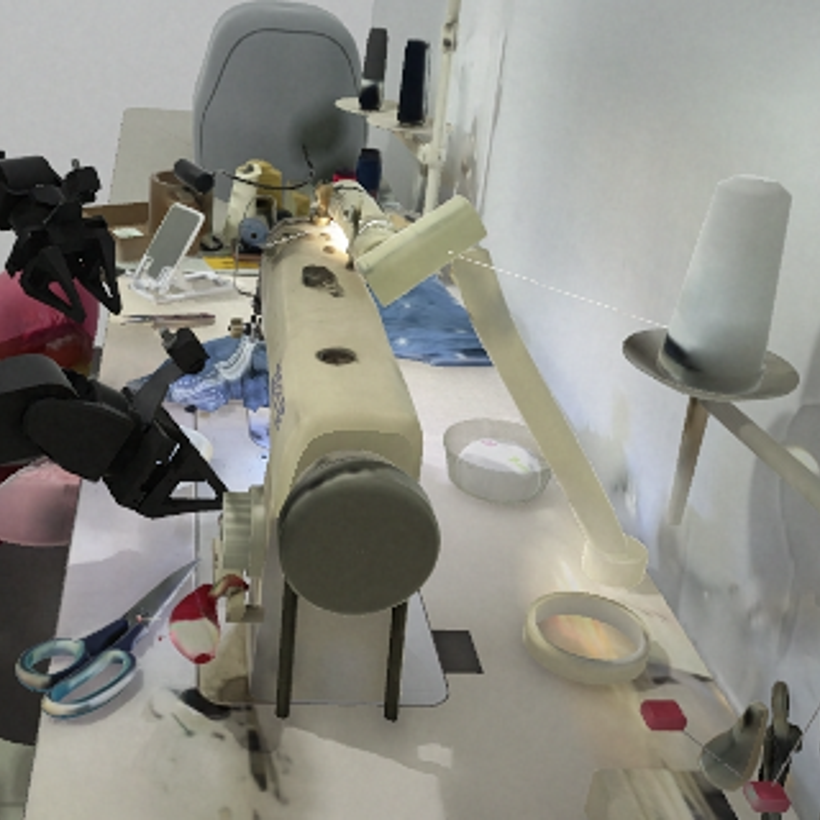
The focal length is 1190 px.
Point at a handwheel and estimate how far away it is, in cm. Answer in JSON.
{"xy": [362, 539], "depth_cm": 69.9}
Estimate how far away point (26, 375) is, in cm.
88.0
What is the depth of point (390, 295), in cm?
92.7
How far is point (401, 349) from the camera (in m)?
1.393
